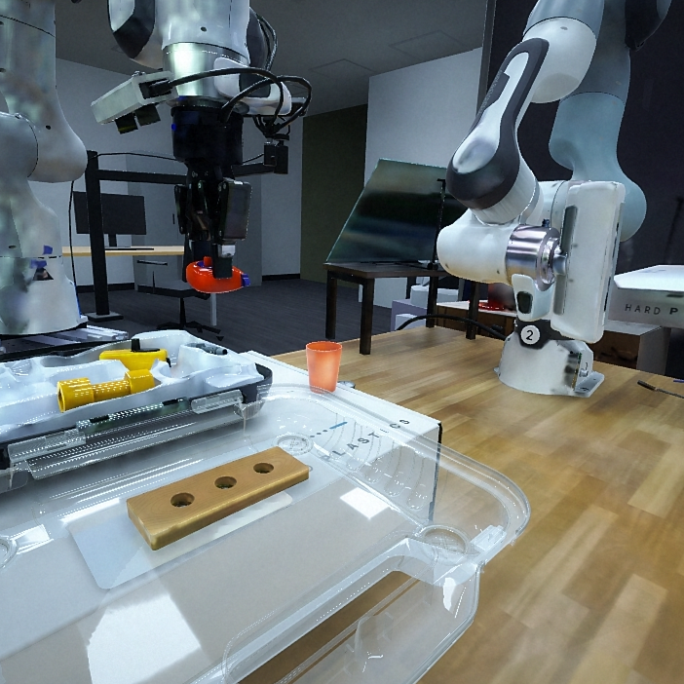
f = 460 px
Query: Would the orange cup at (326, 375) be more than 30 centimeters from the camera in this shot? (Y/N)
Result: Y
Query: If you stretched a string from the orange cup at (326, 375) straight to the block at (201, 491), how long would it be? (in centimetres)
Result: around 23 centimeters
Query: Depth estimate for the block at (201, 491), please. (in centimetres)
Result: around 29 centimeters
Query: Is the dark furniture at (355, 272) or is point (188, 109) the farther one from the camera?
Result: the dark furniture at (355, 272)
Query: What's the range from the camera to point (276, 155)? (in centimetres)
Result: around 104 centimeters
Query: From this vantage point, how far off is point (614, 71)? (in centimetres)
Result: around 78 centimeters
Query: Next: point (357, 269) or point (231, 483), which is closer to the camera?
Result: point (231, 483)
